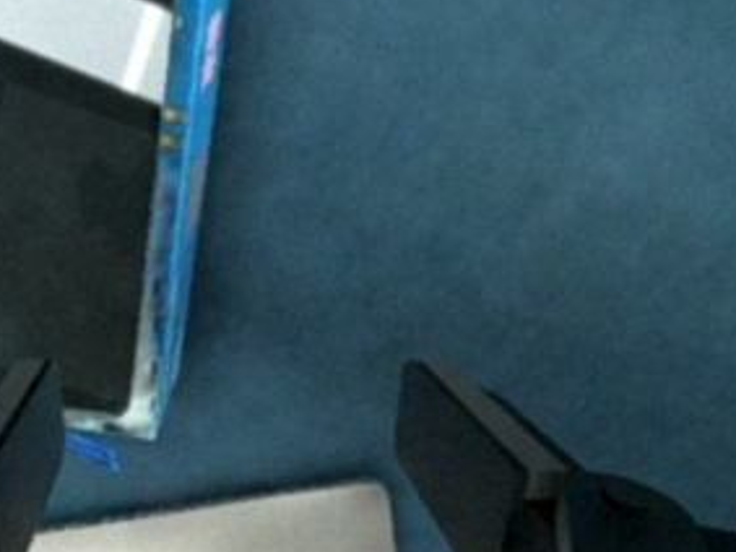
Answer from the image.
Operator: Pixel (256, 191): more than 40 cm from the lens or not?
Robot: No.
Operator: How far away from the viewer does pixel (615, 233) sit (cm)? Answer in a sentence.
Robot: The depth is 26.2 cm.
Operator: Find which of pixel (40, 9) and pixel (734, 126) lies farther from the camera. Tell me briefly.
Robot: Pixel (734, 126).
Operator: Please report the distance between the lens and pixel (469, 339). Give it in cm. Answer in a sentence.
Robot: The depth is 26.0 cm.
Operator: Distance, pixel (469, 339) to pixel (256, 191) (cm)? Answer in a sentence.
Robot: That's roughly 11.2 cm.
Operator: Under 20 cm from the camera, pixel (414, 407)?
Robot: Yes.
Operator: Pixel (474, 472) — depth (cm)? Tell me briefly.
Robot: Roughly 8.8 cm from the viewpoint.
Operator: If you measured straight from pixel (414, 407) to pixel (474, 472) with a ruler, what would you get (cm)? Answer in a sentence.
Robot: I get 2.1 cm.
